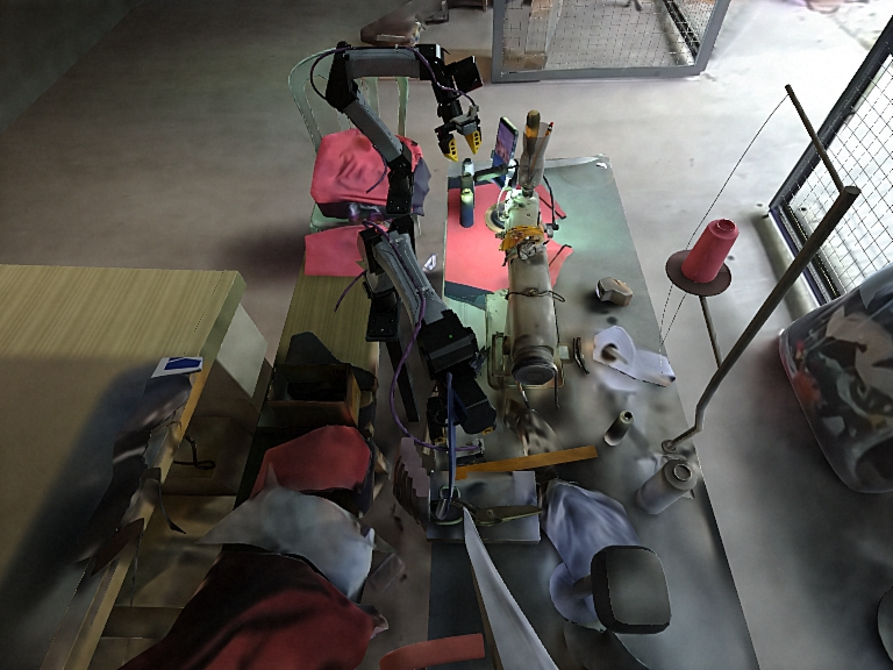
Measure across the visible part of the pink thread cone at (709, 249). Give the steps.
Actual size ≈ 5.3 cm
Edge pixels: (696, 241), (724, 259)
Apparent size = sqrt((724 - 696)^2 + (259 - 241)^2) = 33 px
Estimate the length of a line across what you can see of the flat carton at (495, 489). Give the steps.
Actual size ≈ 15.2 cm
Edge pixels: (458, 489), (536, 489)
Apparent size = 536 - 458 = 78 px
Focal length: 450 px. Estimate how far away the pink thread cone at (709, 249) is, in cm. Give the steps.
Distance = focal length * actual size / apparent size = 450 * 5.3 / 33 = 72.3 cm
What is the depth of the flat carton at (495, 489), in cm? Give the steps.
Distance = focal length * actual size / apparent size = 450 * 15.2 / 78 = 87.7 cm
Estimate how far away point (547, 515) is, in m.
0.866
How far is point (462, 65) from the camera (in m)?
1.135
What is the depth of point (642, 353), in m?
1.054
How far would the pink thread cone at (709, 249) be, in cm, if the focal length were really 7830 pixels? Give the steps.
Distance = focal length * actual size / apparent size = 7830 * 5.3 / 33 = 1257.5 cm
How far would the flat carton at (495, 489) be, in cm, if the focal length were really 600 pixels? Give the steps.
Distance = focal length * actual size / apparent size = 600 * 15.2 / 78 = 116.9 cm
